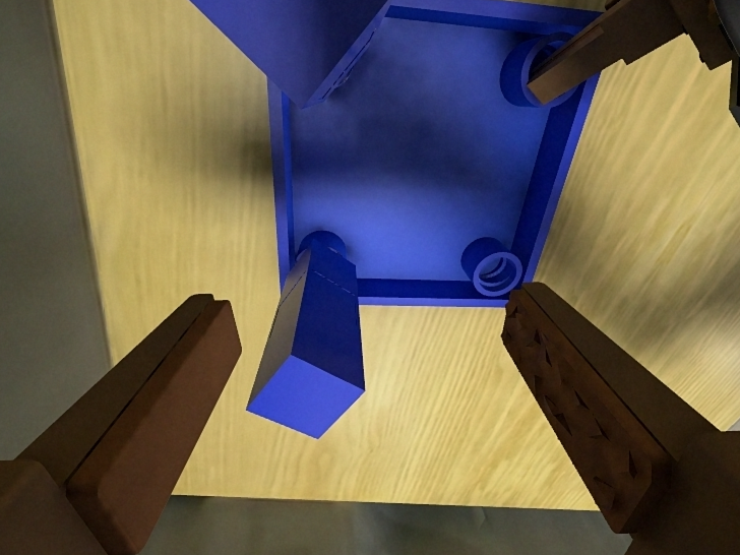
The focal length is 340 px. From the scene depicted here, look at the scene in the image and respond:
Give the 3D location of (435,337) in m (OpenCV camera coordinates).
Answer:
(0.053, 0.049, 0.273)

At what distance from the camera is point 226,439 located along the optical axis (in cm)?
31.1

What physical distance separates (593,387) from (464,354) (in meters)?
0.25

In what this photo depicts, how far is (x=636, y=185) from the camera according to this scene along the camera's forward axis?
0.734 ft

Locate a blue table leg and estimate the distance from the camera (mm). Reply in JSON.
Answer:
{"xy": [311, 380], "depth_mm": 112}

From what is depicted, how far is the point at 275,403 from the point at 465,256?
0.519 feet

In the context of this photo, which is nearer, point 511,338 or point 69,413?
point 69,413

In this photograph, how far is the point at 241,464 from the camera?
1.078 feet

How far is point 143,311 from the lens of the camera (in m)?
0.24

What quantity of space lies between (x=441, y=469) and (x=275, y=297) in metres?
0.26

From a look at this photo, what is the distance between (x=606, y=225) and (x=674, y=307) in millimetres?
112

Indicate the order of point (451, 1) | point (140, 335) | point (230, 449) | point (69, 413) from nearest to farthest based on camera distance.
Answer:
point (69, 413), point (451, 1), point (140, 335), point (230, 449)

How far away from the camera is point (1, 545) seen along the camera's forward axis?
0.03 m

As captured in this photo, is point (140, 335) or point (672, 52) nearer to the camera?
point (672, 52)

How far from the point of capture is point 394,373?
0.944 ft

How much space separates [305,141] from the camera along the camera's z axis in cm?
19.2

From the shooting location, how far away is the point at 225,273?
233 mm

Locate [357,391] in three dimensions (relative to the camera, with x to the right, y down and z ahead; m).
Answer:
(-0.004, 0.039, 0.116)
